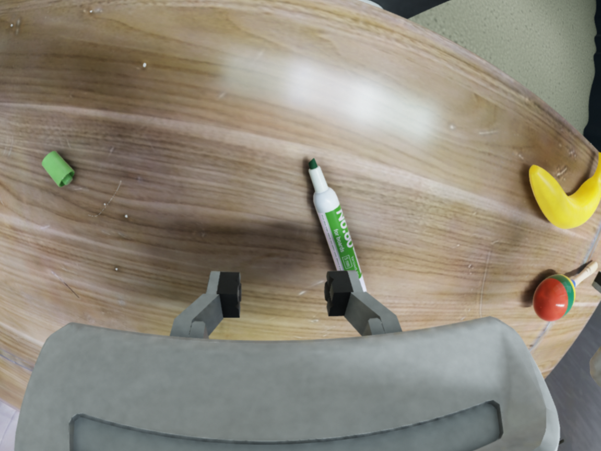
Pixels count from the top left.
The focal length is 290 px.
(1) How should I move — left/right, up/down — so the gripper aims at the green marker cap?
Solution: Left by 15.8 cm and up by 3.7 cm
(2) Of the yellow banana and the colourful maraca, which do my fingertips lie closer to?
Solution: The yellow banana
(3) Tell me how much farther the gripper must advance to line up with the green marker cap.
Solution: ~5.9 cm
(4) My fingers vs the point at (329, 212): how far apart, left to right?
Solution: Right by 3.3 cm
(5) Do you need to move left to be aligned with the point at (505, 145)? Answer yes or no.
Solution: No
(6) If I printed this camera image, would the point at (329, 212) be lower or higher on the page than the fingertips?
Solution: Higher
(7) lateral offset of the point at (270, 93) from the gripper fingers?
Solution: Left by 0.6 cm
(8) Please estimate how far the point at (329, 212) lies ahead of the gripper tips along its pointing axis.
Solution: ~5.5 cm
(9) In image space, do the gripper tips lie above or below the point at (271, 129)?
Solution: Below
